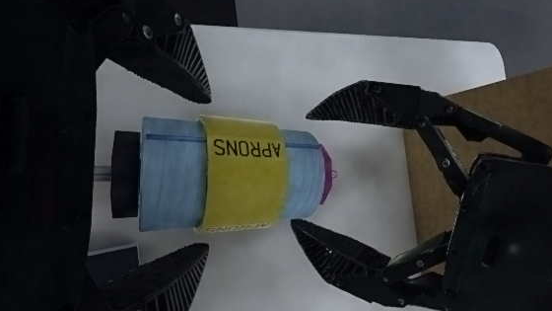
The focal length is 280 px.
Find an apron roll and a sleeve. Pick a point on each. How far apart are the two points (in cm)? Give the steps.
Apron roll: at (177, 177), depth ≈ 14.8 cm
Sleeve: at (252, 176), depth ≈ 16.4 cm
Difference across the image ≈ 3.6 cm
Depth difference = 16.4 − 14.8 = 1.6 cm
Total distance = √(difference across the image² + depth difference²) = √(3.6² + 1.6²) = 3.9 cm
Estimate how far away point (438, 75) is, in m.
0.381
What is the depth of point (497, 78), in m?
0.461
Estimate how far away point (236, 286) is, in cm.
23.1
